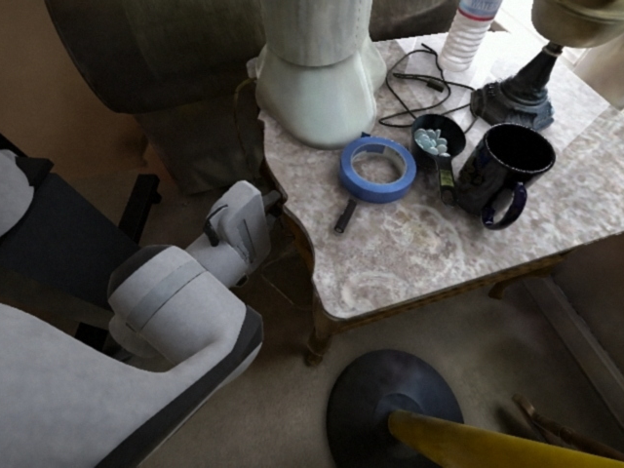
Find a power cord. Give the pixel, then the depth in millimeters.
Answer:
(438, 87), 522 millimeters

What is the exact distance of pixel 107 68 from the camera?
52.9 centimetres

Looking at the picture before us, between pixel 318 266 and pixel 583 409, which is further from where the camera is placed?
pixel 583 409

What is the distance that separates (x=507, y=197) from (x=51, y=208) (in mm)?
613

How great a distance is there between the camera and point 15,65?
1.435 metres

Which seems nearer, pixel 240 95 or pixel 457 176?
pixel 457 176

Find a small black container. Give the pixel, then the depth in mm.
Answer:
(444, 172), 384 mm

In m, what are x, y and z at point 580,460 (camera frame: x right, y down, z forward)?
(0.194, 0.163, 0.198)

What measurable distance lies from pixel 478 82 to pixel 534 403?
0.841 m

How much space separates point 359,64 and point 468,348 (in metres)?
0.816

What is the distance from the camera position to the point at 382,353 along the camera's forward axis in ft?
2.601

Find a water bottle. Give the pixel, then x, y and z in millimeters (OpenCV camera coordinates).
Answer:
(475, 11), at (276, -374, 469)

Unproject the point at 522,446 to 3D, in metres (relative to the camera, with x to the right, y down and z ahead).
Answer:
(0.194, 0.195, 0.255)

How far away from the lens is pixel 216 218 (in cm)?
37.9

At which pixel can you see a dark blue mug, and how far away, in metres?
[504,175], 0.321 metres

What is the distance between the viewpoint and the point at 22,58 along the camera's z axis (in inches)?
57.77

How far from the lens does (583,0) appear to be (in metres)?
0.323

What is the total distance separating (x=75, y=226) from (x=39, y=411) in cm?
42.9

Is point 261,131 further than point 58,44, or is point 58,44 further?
point 58,44

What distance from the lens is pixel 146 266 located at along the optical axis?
30.3cm

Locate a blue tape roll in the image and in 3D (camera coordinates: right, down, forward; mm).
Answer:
(391, 150), at (121, -125, 424)

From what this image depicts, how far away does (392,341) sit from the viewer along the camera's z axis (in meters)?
0.836
